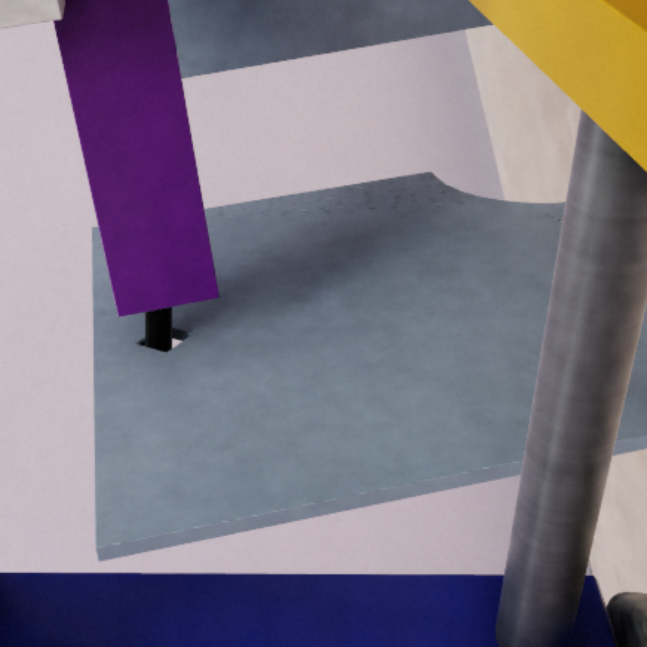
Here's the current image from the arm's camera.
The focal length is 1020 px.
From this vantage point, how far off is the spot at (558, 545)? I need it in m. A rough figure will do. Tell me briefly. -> 0.06m, roughly.
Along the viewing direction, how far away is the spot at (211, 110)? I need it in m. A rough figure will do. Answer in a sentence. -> That's 0.55m.
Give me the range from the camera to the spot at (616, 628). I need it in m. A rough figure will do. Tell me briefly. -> Somewhere near 0.07m.
